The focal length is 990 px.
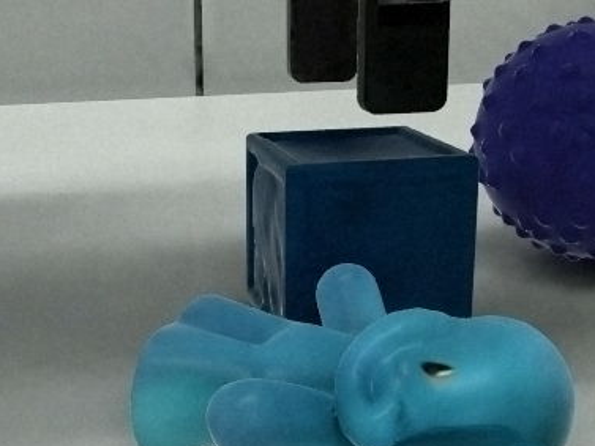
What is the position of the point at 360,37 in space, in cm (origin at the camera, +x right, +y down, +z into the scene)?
(1.6, -4.6, 24.5)

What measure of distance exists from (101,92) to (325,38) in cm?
47.5

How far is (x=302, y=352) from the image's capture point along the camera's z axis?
0.680 ft

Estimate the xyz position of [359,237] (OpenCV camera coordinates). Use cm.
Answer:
(1.6, 0.4, 26.9)

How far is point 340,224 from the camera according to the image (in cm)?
26.7

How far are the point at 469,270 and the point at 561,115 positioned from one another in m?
0.075

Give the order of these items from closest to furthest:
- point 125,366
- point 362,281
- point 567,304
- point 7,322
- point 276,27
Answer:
point 362,281, point 125,366, point 7,322, point 567,304, point 276,27

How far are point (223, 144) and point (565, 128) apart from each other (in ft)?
0.948

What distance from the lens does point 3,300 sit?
1.043 feet

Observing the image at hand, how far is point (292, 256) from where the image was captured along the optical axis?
0.264 meters

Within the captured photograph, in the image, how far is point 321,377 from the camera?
0.669 feet

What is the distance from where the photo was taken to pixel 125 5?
2.441 ft

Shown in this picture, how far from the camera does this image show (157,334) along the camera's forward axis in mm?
215

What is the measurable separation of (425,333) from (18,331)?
14.6cm

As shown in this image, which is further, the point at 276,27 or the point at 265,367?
the point at 276,27

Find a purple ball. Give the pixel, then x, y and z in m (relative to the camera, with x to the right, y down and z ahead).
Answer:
(578, 159), at (0.089, -0.020, 0.322)

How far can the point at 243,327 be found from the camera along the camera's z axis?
0.728 ft

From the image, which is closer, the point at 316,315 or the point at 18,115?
the point at 316,315
